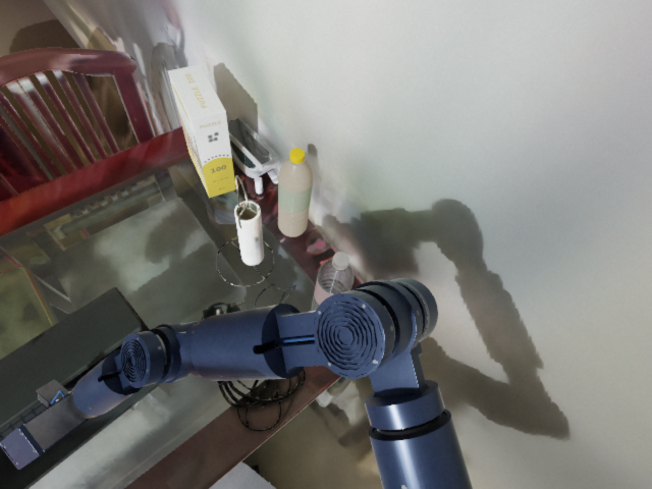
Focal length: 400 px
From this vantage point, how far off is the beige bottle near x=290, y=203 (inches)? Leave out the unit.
34.7
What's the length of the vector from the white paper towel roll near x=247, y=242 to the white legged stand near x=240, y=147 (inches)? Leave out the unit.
11.4
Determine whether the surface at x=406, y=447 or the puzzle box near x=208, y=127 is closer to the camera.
surface at x=406, y=447
